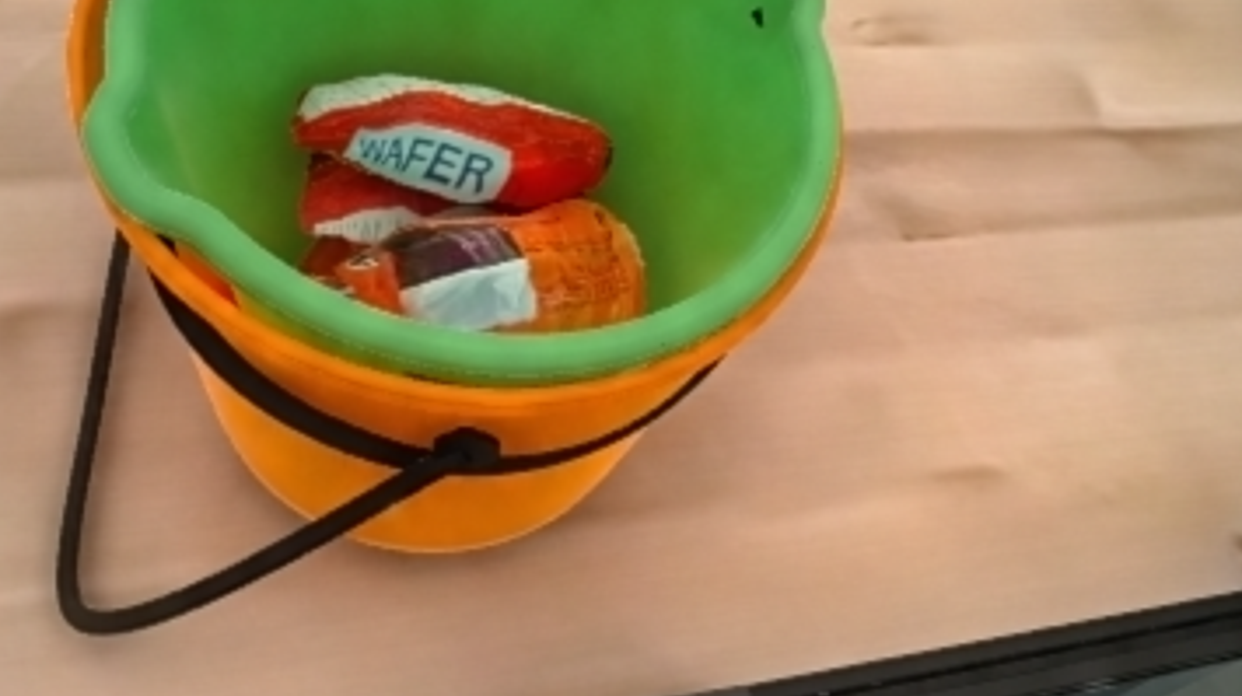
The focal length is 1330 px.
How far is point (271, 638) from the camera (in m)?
0.369
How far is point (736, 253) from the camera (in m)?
0.331
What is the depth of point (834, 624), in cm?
41.3
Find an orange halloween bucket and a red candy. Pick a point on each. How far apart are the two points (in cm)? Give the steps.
Orange halloween bucket: at (400, 508), depth ≈ 34.6 cm
Red candy: at (484, 155), depth ≈ 36.4 cm
Difference across the image ≈ 9.6 cm
Depth difference = 36.4 - 34.6 = 1.8 cm
Straight-line distance = √(difference across the image² + depth difference²) = √(9.6² + 1.8²) = 9.8 cm
